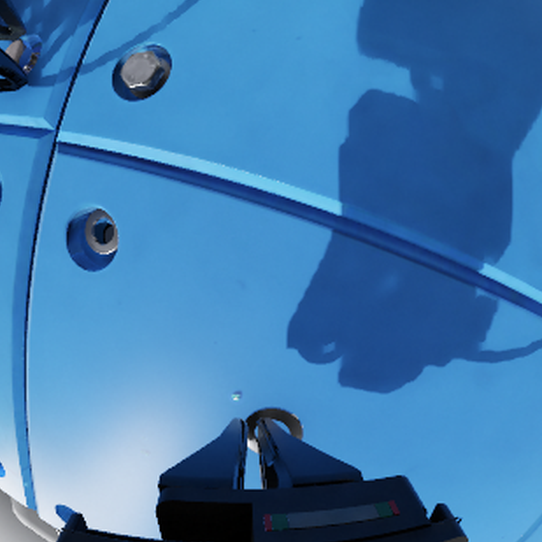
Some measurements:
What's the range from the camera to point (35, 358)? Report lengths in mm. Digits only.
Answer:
203
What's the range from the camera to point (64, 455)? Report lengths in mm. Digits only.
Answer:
217
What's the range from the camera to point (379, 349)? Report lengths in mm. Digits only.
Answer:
181
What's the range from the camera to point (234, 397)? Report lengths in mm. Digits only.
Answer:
193
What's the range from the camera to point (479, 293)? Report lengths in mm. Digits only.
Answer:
171
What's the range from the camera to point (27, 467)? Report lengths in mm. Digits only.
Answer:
234
